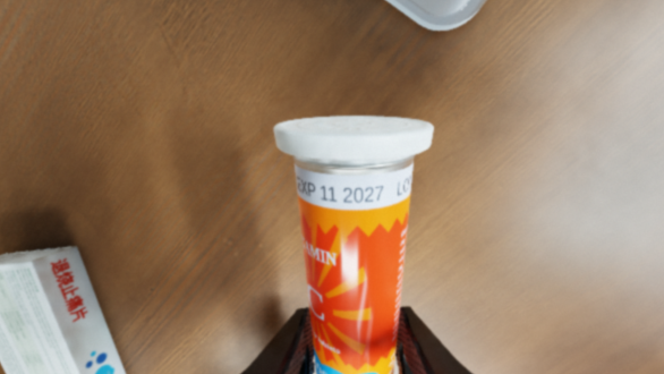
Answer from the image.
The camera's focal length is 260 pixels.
[request] Would moving the gripper 100 mm in its pointing direction leave it still before the white box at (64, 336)? (yes/no)
[reply] no
[request] For alignment with the white box, is a left correction of the hand required? (yes/no)
[reply] yes
[request] On the wrist camera, does the arm need to shift up or down to be pointed dead at the white box?
[reply] down
